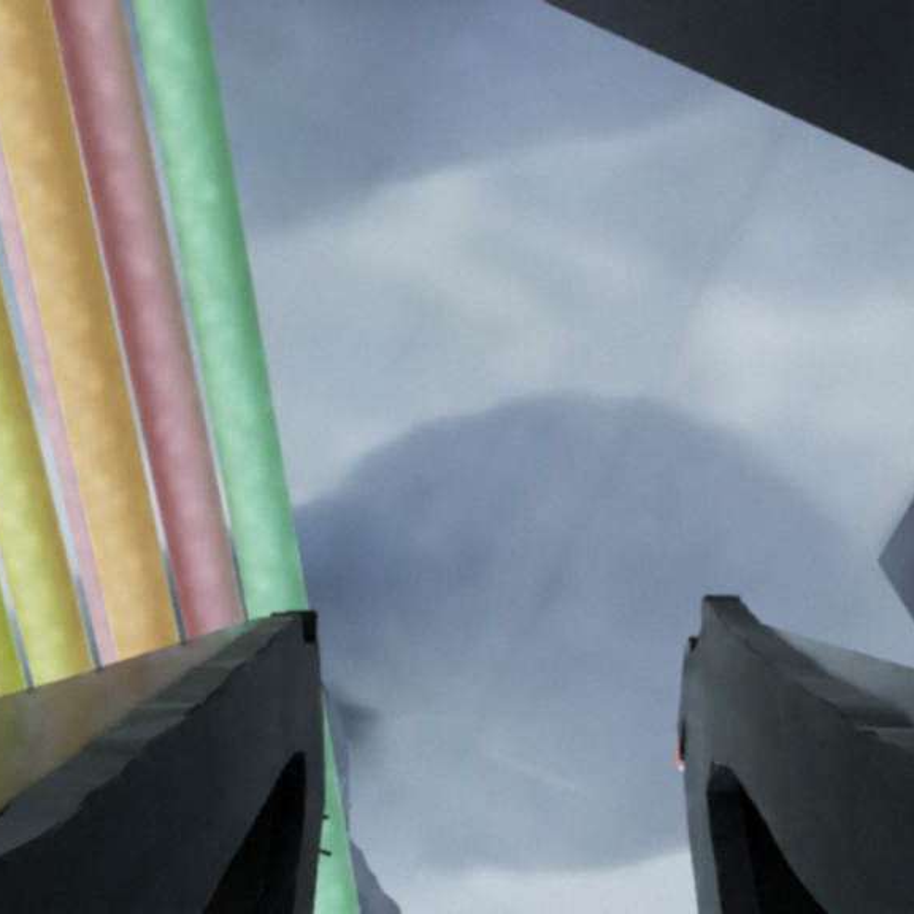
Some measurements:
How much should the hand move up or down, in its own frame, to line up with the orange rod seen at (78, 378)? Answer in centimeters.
Move 1.8 cm up.
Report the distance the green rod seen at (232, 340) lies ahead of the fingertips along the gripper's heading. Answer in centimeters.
Around 2.6 cm forward.
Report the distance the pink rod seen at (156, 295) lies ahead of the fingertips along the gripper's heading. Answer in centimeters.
Around 2.6 cm forward.
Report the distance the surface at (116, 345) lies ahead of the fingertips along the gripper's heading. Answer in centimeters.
Around 2.3 cm forward.
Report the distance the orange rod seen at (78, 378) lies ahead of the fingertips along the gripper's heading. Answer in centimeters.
Around 2.0 cm forward.
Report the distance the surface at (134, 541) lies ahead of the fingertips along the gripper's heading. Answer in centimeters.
Around 2.0 cm forward.
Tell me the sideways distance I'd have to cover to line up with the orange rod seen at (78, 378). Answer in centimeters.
Just about 3.6 cm left.
